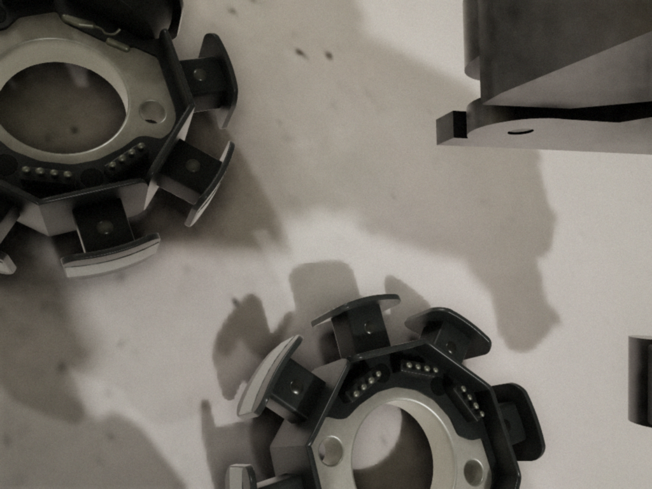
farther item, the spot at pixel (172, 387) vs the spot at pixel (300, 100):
spot at pixel (300, 100)
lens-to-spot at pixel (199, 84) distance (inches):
5.5
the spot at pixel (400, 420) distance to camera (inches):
6.1
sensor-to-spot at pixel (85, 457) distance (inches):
4.8
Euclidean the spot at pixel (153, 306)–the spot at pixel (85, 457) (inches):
1.5
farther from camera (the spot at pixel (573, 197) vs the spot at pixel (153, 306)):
spot at pixel (573, 197)
